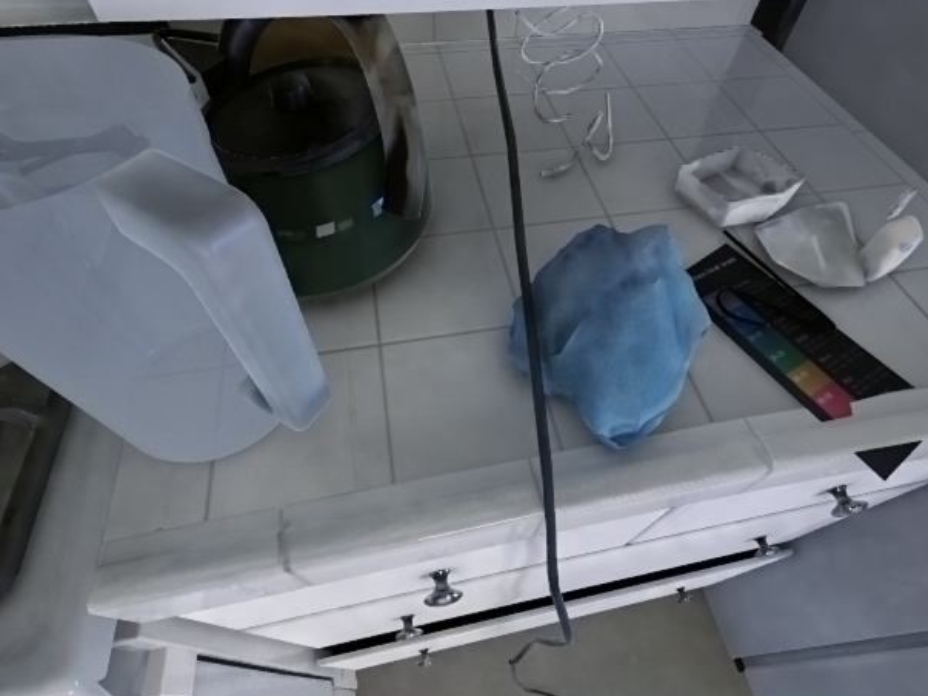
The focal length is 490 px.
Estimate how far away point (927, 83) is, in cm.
51.6
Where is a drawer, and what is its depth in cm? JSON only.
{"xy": [340, 656], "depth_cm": 67.9}
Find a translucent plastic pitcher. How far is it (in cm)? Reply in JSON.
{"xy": [88, 173], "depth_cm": 26.0}
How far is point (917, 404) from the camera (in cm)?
35.6
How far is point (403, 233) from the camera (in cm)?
38.0
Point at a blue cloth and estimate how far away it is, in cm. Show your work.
Position in the image: (607, 311)
Endpoints: (611, 226), (637, 441)
Span in the image = sqrt((637 - 611)**2 + (441 - 226)**2) = 217 px
True span ~ 13.8 cm
Distance = focal length * true span / span in the image = 490 * 13.8 / 217 = 31.2 cm
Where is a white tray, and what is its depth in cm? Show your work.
Position in the image: (730, 191)
Endpoints: (685, 164), (780, 209)
Span in the image = sqrt((780 - 685)**2 + (209 - 164)**2) = 105 px
True span ~ 10.3 cm
Distance = focal length * true span / span in the image = 490 * 10.3 / 105 = 48.1 cm
